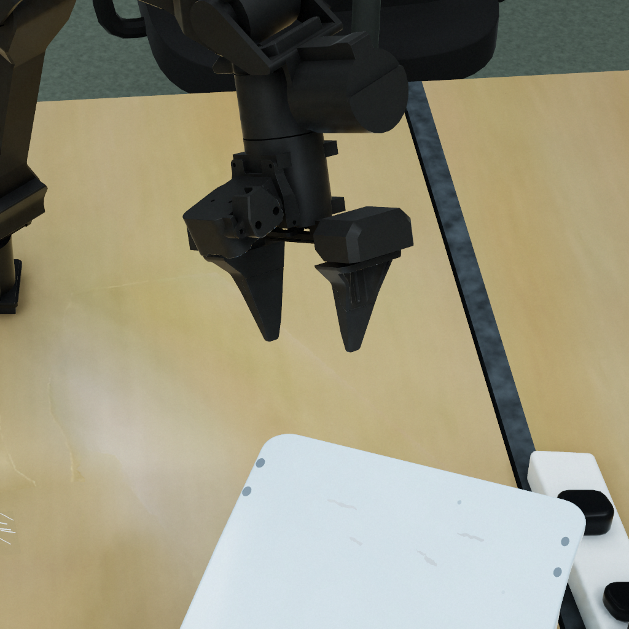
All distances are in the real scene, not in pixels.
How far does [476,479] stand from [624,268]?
1.606 ft

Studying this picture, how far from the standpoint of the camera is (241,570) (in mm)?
1363

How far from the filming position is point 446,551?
4.535 ft

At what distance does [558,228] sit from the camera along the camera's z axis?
190.3cm

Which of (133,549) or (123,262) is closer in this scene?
(133,549)

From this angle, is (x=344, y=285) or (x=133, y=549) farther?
(x=133, y=549)

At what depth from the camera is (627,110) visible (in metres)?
2.055

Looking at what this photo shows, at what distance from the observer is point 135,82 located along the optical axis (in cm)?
330.9

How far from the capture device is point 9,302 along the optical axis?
1774 mm

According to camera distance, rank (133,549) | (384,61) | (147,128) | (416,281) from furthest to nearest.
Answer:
1. (147,128)
2. (416,281)
3. (133,549)
4. (384,61)

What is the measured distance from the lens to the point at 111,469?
1.643 metres

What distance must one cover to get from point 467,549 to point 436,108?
30.17 inches

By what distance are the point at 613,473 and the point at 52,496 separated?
475mm

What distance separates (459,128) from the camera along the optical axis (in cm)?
202.1

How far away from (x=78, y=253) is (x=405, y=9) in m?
0.920

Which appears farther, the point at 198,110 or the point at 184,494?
the point at 198,110

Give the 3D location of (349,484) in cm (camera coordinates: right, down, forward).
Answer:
(2.6, 12.5, 142.8)

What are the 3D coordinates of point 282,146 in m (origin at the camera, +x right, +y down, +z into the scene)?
(-0.022, -0.117, 1.352)

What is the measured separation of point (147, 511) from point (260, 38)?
45.8 cm

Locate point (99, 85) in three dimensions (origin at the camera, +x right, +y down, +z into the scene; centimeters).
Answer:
(-36.4, -38.8, 330.0)

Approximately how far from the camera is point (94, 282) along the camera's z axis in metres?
1.821

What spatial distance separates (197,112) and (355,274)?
71.1 cm

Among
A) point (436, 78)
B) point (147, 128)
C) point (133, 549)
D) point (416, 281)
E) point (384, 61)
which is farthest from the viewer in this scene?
point (436, 78)
